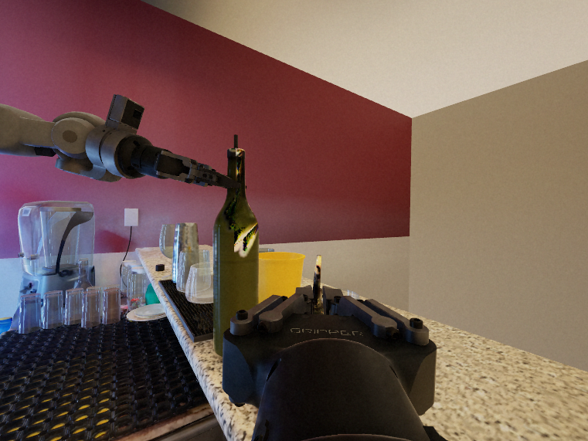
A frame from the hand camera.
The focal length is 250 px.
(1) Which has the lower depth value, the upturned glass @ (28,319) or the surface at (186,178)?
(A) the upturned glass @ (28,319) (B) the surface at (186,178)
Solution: B
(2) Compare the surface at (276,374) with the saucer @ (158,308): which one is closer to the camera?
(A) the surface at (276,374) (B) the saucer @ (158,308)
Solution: A
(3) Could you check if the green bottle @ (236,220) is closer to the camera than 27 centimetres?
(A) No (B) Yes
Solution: A
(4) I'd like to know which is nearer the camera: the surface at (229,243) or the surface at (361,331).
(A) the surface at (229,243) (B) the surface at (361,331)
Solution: B
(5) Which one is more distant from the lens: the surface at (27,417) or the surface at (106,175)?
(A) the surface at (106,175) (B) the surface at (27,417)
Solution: B
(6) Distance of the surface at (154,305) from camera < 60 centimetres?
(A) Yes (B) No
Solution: B
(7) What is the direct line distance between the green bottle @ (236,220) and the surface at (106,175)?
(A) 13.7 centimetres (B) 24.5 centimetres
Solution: B
